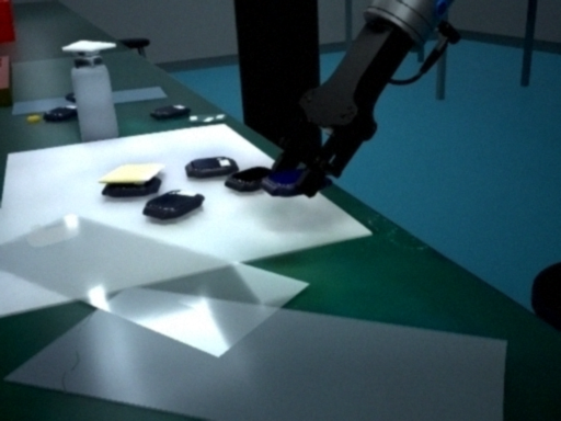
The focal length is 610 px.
Q: depth of the spot at pixel (220, 180)
Report lengths in millimetres. Return JSON.
A: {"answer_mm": 655}
Q: Along the viewing direction, how far away is the clear plastic sheet at pixel (191, 293), in millimetres? Return JSON.
A: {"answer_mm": 434}
Q: The grey bottle at pixel (102, 127) and the pale yellow card at pixel (133, 170): which of them is farther from the lens? Return JSON.
A: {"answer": "grey bottle"}
Q: is the camera less than 400 mm away from the spot at pixel (127, 177)
Return JSON.
A: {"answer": false}
Q: Of the black smartwatch at pixel (281, 186) and the spot at pixel (106, 148), which is a longer way from the camera? Return JSON.
A: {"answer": "spot at pixel (106, 148)"}
Q: Is the spot at pixel (258, 235) further away from the camera than the spot at pixel (248, 57)? Return JSON.
A: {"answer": false}
Q: Check which of the spot at pixel (240, 34) and the spot at pixel (73, 36) is farther from the camera. Return JSON.
A: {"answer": "spot at pixel (73, 36)"}
